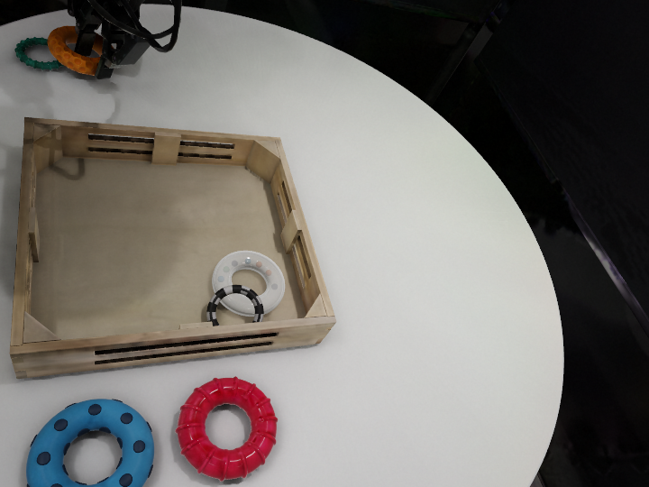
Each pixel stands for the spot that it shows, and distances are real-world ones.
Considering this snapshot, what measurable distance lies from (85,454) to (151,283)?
18.0 centimetres

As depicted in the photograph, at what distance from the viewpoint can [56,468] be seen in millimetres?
408

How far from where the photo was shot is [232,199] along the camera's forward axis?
666 mm

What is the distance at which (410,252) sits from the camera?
726mm

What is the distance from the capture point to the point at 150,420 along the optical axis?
0.48 metres

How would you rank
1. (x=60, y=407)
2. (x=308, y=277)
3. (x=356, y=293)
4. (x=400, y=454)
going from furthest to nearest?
(x=356, y=293)
(x=308, y=277)
(x=400, y=454)
(x=60, y=407)

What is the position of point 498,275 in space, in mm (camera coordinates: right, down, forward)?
(262, 48, 762)

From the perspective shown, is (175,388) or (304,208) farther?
(304,208)

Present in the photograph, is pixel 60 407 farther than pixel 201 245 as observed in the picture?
No

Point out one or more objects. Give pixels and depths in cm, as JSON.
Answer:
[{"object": "wooden tray", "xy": [170, 204], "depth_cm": 62.8}, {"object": "teal green ring", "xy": [50, 66], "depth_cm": 68.6}, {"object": "white ring", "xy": [233, 264], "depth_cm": 58.1}, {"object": "blue ring", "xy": [133, 468], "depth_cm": 42.4}, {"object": "red ring", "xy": [201, 458], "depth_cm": 44.9}]

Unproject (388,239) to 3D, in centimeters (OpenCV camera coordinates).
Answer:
(9.3, -0.6, 72.7)

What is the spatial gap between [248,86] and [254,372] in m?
0.49

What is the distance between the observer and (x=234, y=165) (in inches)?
27.70

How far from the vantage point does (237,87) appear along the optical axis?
0.81 meters

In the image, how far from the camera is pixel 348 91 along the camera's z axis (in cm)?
91.5

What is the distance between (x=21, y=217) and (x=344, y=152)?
468 mm

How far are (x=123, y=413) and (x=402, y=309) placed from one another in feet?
1.17

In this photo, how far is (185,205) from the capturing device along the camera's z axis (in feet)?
2.08
